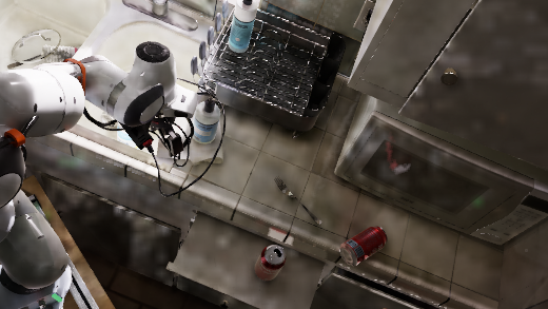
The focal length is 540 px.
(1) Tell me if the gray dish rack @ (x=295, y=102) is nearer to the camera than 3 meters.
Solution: yes
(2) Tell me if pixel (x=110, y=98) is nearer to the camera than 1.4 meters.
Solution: yes
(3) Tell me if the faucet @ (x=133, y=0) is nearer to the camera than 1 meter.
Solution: no
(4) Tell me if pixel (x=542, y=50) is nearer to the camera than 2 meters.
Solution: yes
